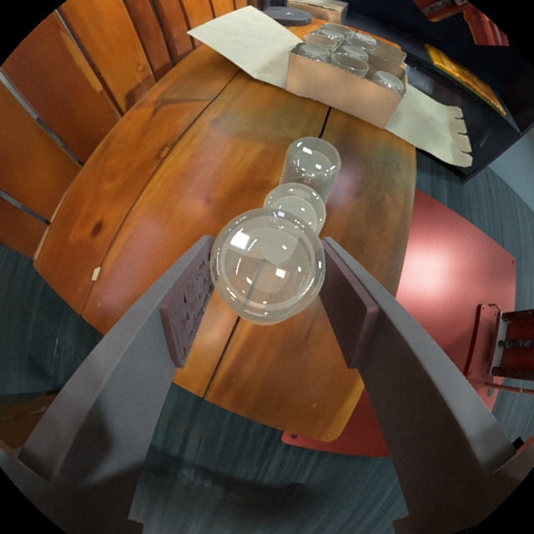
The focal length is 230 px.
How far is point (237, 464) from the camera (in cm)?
51.3
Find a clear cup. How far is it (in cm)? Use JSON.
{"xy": [261, 280], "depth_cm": 7.8}
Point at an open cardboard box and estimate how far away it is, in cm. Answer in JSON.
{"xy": [276, 63], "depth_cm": 26.7}
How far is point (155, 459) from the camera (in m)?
0.500
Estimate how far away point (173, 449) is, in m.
0.515
